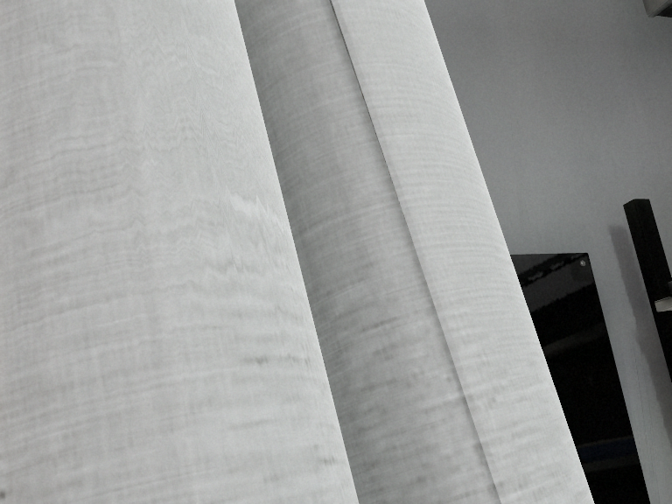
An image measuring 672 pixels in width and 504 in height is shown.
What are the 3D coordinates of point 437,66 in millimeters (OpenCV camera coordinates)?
(34, -63, 259)

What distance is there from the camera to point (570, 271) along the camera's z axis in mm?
1835

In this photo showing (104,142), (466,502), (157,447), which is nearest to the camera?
(157,447)

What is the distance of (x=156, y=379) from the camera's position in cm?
13.2

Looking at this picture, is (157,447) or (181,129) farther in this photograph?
(181,129)

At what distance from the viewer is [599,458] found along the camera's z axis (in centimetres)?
168.5

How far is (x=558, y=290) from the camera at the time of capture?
180.1cm

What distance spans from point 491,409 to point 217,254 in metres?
0.095

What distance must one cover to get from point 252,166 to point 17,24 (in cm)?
5.6

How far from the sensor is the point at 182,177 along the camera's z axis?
150 millimetres

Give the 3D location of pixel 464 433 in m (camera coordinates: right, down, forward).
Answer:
(0.033, 0.047, 0.200)

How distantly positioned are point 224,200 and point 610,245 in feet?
6.321

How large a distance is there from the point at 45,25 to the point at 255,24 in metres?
0.098

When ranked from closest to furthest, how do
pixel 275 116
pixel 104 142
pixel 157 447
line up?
1. pixel 157 447
2. pixel 104 142
3. pixel 275 116

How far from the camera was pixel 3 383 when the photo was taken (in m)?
0.134

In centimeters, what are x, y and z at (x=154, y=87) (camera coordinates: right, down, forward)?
(-3.7, -3.3, 15.6)

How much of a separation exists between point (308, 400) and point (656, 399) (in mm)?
1864

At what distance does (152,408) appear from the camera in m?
0.130

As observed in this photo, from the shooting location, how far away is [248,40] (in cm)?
24.7

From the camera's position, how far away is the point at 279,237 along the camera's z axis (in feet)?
0.537

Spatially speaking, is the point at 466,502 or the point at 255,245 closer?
the point at 255,245

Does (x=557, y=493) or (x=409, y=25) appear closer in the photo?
(x=557, y=493)
